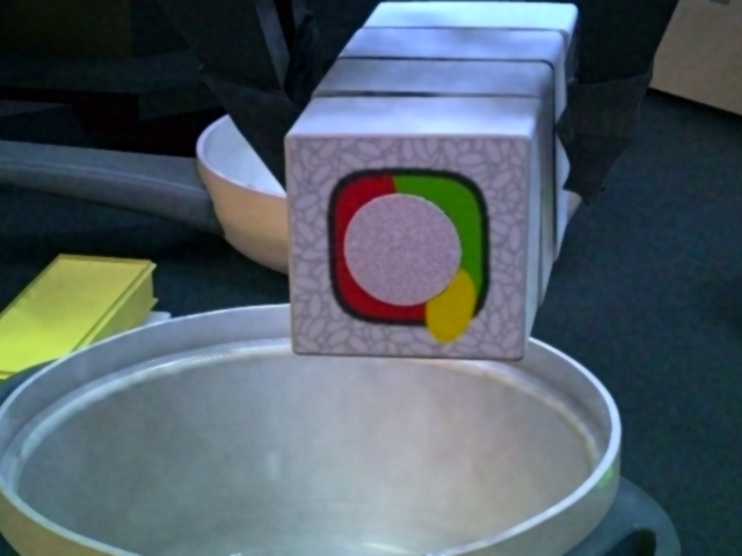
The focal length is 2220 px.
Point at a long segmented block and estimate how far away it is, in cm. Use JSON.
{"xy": [420, 225], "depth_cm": 33.1}
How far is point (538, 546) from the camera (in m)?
0.373
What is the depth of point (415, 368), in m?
0.459
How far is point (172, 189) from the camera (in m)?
0.632
